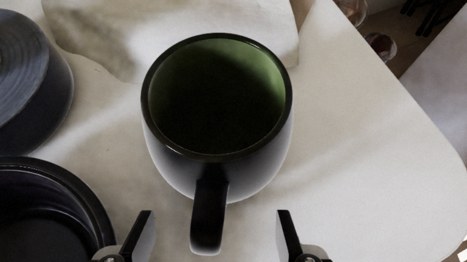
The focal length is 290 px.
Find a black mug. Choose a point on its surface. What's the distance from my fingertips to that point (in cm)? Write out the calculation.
Where the fingertips would meet: pixel (216, 215), depth ≈ 17.9 cm
Black mug: pixel (238, 115), depth ≈ 26.6 cm
Forward = object depth − fingertip depth = 26.6 − 17.9 = 8.7 cm
Right of the fingertips ≈ 1.5 cm
Down from the fingertips ≈ -6.6 cm
Total distance = √(forward² + right² + down²) = √(8.7² + 1.5² + (-6.6)²) = 11.0 cm
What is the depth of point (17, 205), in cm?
23.9
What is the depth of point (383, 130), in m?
0.28
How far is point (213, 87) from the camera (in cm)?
25.0
